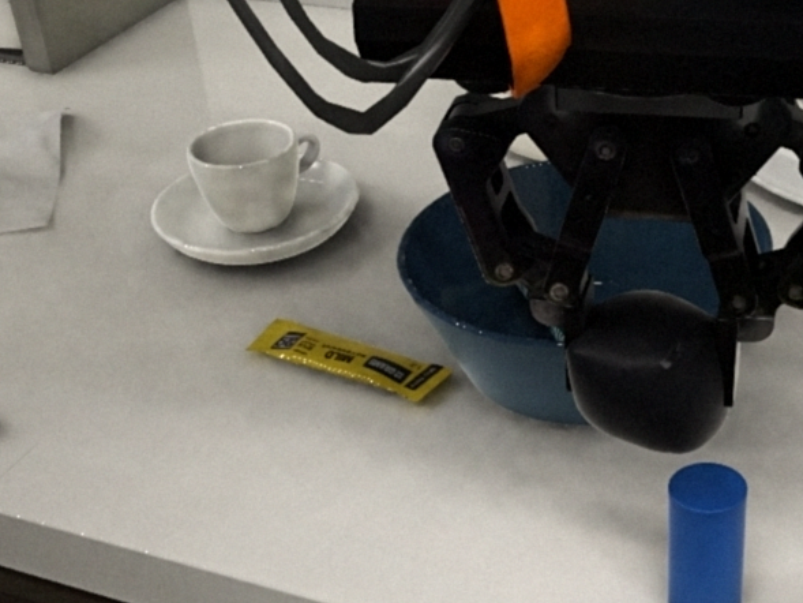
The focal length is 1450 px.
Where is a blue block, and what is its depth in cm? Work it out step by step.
Position in the image: (708, 508)
Endpoints: (668, 545), (744, 546)
Size in pixels = √((744 - 668)² + (546 - 545)²) = 76 px
Real size ≈ 2.9 cm
Depth = focal length × real size / size in pixels = 1450 × 2.9 / 76 = 55.3 cm
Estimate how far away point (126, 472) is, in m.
0.674
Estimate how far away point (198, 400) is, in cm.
71.8
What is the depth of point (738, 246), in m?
0.454
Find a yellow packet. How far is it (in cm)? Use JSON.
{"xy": [404, 377], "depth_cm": 70.9}
